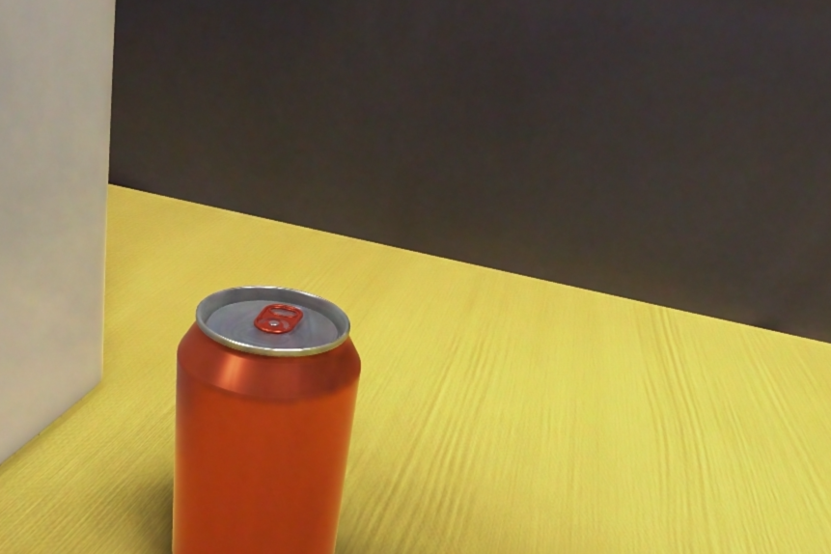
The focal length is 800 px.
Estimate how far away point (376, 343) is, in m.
0.55
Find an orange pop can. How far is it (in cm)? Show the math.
Pixel: (236, 420)
Edges: (174, 443), (349, 448)
Span in the image = √((349 − 174)² + (448 − 443)²) = 175 px
Real span ≈ 6.3 cm
Distance = focal length × real span / span in the image = 800 × 6.3 / 175 = 28.8 cm
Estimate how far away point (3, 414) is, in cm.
35.8
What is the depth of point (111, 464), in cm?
38.1
